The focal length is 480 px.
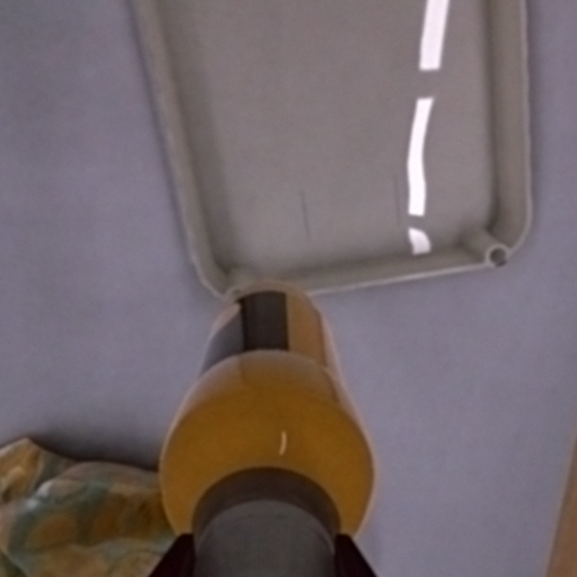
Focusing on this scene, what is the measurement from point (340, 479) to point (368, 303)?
0.226m

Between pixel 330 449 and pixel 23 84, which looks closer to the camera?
pixel 330 449

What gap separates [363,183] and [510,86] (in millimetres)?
99

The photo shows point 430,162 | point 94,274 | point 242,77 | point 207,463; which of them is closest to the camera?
point 207,463

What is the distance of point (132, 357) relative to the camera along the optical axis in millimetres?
349

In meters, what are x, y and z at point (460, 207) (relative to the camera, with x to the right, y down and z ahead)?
(0.111, -0.053, 0.310)

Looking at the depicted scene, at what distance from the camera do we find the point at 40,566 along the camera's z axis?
0.308 metres

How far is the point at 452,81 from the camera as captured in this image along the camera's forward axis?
283 millimetres

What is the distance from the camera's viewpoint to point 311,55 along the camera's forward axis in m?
0.275

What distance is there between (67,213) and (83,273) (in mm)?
42

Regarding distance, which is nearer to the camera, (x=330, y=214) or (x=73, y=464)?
(x=330, y=214)

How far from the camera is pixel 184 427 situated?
4.98 inches

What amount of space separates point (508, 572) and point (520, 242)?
30.0 cm

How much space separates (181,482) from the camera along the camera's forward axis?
0.401 feet

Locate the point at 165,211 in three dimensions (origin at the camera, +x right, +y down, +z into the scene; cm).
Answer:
(-8.2, -5.2, 31.4)

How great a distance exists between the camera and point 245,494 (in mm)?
110

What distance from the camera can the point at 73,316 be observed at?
337 mm
